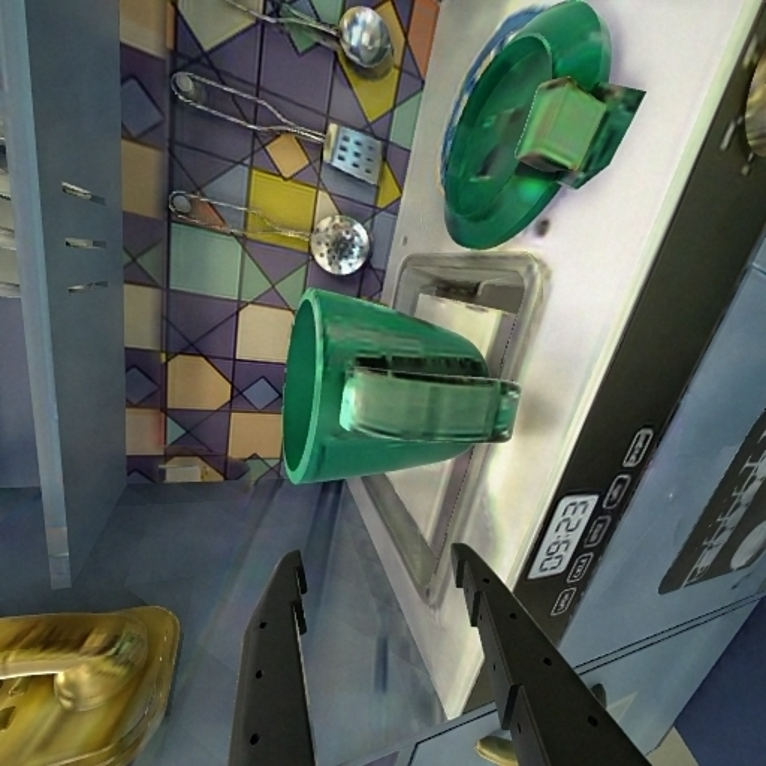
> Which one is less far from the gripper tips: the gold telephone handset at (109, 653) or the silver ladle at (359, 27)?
The gold telephone handset, it's closer.
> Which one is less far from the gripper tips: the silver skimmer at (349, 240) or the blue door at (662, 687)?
The silver skimmer, it's closer.
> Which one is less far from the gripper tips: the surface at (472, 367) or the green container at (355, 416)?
The green container at (355, 416), it's closer.
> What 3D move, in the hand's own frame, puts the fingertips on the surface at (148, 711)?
The hand-frame displacement from the fingertips to the surface at (148, 711) is 11.5 cm to the left, 11.3 cm down and 0.7 cm forward.
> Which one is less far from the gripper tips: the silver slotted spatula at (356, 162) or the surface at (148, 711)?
The surface at (148, 711), it's closer.
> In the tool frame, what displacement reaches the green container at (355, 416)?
It's 1.5 cm to the left, 3.0 cm up and 3.0 cm forward.
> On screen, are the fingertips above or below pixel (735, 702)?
In the shot, the fingertips are above pixel (735, 702).
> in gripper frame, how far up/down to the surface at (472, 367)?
The up/down move of the end effector in its own frame that lines it up with the surface at (472, 367) is 3.0 cm up.
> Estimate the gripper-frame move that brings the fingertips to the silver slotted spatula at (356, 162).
In the gripper's frame, the offset from the fingertips to the silver slotted spatula at (356, 162) is 2.6 cm to the left, 15.0 cm up and 23.2 cm forward.
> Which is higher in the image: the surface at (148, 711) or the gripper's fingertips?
The gripper's fingertips are higher in the image.
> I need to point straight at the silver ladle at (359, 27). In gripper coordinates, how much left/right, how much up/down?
Aligning the claw with the silver ladle at (359, 27) in the gripper frame takes 2.2 cm to the left and 23.5 cm up.
